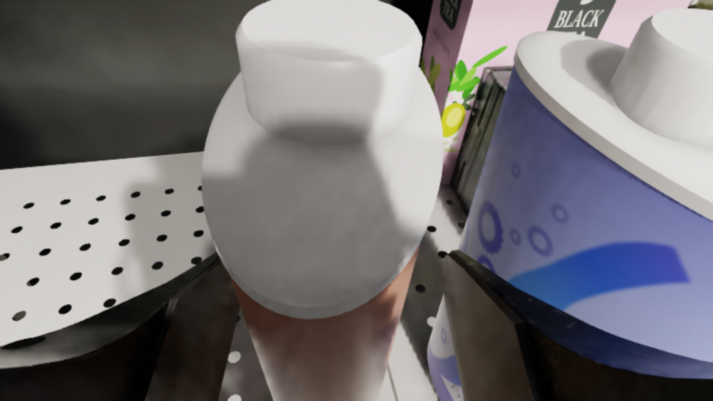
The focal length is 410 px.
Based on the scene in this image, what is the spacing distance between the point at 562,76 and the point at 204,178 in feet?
0.315

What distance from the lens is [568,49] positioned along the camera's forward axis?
4.84 inches

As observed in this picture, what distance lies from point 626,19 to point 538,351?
291 millimetres

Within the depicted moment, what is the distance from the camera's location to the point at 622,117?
9.9cm

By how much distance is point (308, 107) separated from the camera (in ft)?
0.251

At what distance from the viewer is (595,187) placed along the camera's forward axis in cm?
10.4

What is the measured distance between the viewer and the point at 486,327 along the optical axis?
102 millimetres

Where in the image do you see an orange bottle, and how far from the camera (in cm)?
(289, 179), 7.5 cm

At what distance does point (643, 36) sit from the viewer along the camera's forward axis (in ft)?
0.308

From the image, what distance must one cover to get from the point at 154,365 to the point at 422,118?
0.247 ft

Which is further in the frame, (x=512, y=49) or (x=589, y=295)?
(x=512, y=49)

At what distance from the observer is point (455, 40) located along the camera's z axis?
0.279 meters

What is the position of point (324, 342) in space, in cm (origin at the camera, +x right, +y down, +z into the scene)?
(-0.5, 2.4, 7.1)

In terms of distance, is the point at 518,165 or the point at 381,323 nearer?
the point at 381,323

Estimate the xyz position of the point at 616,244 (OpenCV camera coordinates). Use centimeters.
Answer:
(6.6, 1.1, 10.4)

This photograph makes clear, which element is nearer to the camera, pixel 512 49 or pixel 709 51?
pixel 709 51

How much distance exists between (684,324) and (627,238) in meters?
0.025

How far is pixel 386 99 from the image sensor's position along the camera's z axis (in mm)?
80
